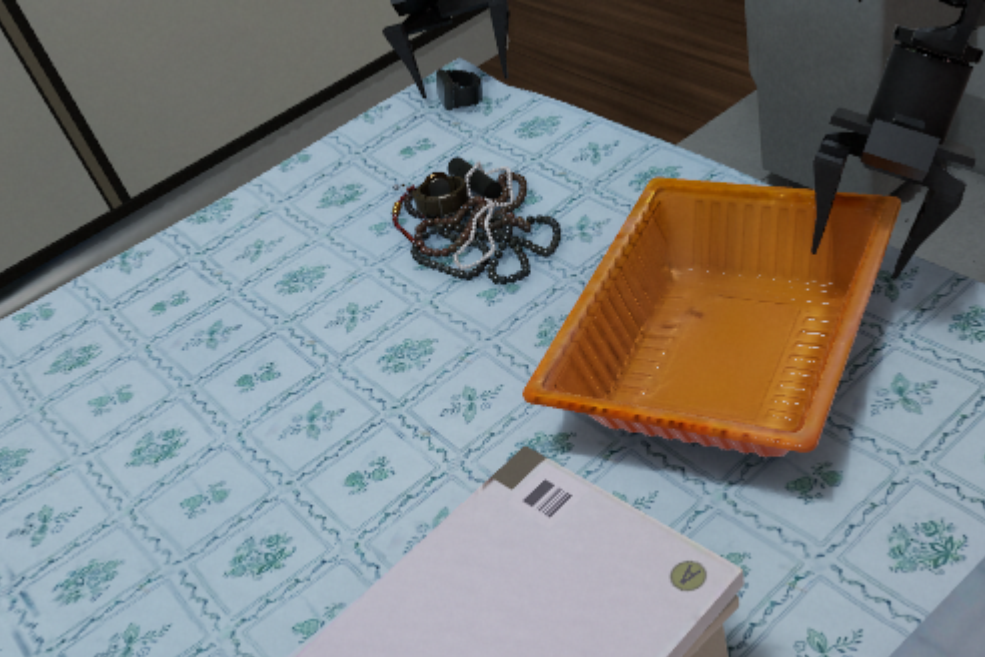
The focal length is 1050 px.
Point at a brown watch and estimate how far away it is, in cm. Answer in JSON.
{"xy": [433, 201], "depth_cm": 99.4}
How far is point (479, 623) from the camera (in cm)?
56.4
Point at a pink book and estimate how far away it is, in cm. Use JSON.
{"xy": [563, 623], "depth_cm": 55.5}
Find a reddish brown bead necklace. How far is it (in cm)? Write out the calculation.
Pixel: (431, 253)
Endpoints: (416, 247), (486, 214)
Size in pixels = √((486 − 416)² + (247 − 214)²) = 77 px
True size ≈ 7.2 cm
Distance from the camera = focal length × true size ÷ size in pixels = 1050 × 7.2 ÷ 77 = 98.2 cm
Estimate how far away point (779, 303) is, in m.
0.847
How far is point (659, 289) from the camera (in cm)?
87.5
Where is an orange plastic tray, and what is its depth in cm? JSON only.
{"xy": [673, 293], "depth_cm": 87.9}
